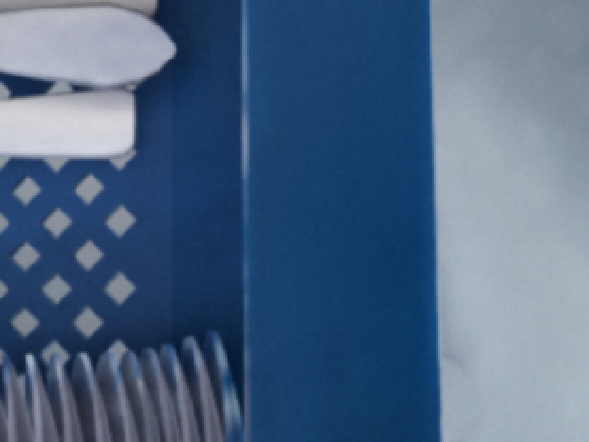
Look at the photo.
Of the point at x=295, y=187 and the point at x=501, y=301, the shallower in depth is the point at x=295, y=187.
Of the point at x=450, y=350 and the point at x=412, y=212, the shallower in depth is the point at x=412, y=212.
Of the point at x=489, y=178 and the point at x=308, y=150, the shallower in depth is the point at x=308, y=150.
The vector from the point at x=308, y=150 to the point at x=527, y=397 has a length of fourteen centimetres.
